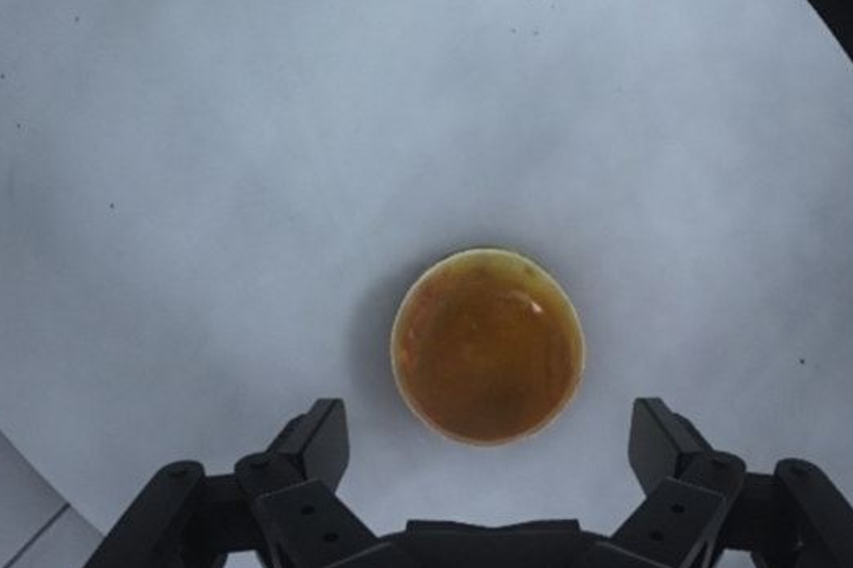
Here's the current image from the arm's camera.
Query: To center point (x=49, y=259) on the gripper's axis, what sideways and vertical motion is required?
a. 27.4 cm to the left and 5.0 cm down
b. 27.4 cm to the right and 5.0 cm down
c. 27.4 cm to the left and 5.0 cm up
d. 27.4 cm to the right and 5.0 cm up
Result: c
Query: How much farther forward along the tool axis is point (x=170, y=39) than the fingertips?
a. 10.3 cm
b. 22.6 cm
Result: a
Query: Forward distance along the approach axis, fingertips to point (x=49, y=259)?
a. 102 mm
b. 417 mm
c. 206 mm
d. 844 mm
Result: a
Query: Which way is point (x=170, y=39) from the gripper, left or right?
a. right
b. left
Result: b
